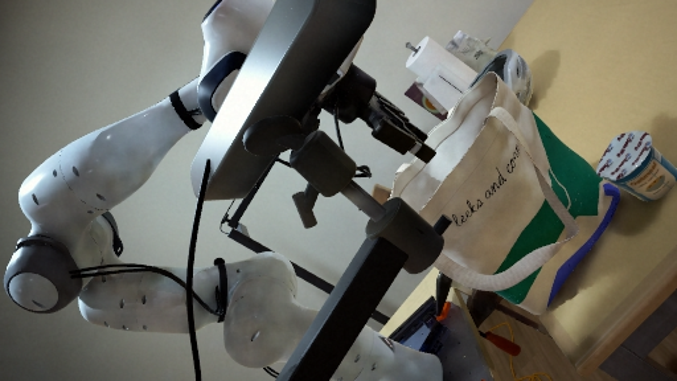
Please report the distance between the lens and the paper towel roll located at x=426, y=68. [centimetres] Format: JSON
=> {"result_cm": 165}
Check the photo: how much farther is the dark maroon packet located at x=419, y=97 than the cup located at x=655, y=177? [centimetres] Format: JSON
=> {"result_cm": 110}
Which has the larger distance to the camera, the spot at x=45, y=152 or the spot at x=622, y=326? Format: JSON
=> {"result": "spot at x=45, y=152"}
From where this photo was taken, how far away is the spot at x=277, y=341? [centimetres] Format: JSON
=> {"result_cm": 76}
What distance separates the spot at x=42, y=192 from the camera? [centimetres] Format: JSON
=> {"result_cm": 72}
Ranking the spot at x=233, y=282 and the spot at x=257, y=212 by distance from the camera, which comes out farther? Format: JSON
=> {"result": "spot at x=257, y=212"}
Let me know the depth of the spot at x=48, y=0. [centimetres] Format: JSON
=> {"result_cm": 186}
